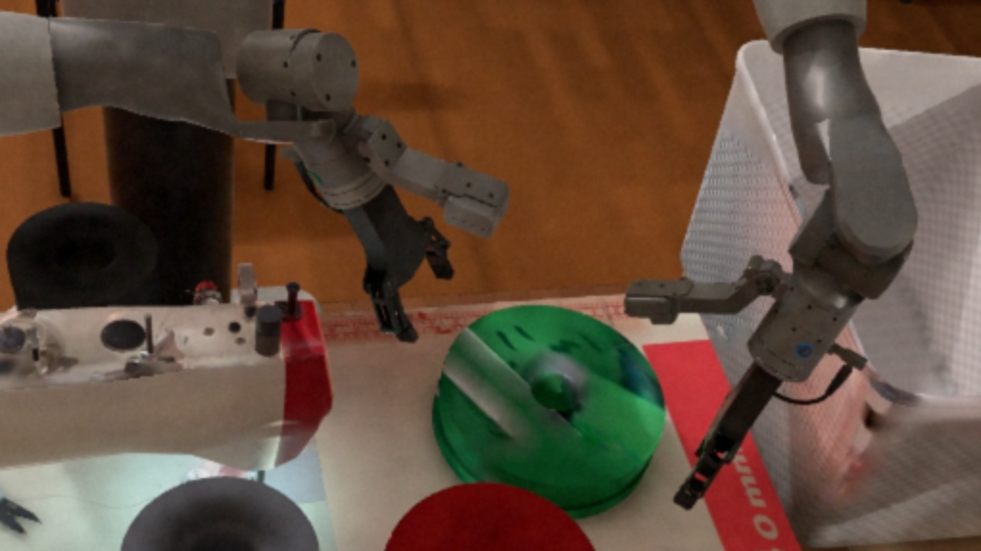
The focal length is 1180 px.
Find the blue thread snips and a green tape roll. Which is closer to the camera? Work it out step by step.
Blue thread snips: pixel (2, 505), depth ≈ 97.7 cm
Green tape roll: pixel (498, 373), depth ≈ 110.3 cm
Depths: 97.7 < 110.3
Closer to the camera: blue thread snips
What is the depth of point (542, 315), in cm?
115.9
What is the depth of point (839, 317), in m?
0.913
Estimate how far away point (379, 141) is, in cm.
91.7
